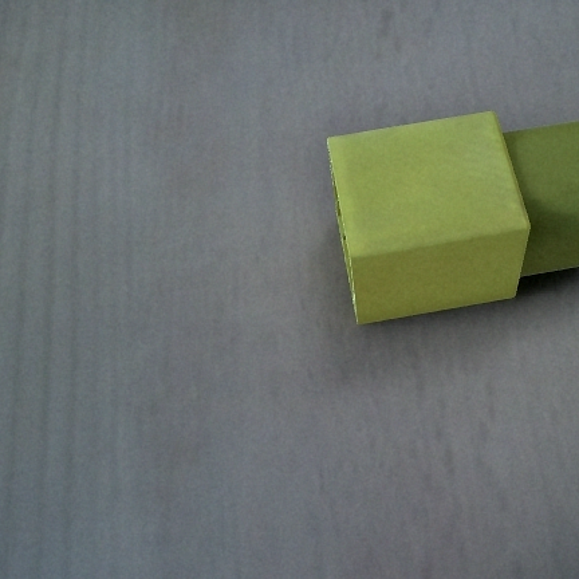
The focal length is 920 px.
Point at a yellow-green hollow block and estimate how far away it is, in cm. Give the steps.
Location: (430, 247)
Edge pixels: (458, 116), (489, 301)
Apparent span = √((489 - 458)² + (301 - 116)²) = 188 px
Real span ≈ 4.1 cm
Distance = focal length · real span / apparent span = 920 · 4.1 / 188 = 20.1 cm
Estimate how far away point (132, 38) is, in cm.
25.2
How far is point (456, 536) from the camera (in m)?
0.186
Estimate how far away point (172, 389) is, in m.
0.203
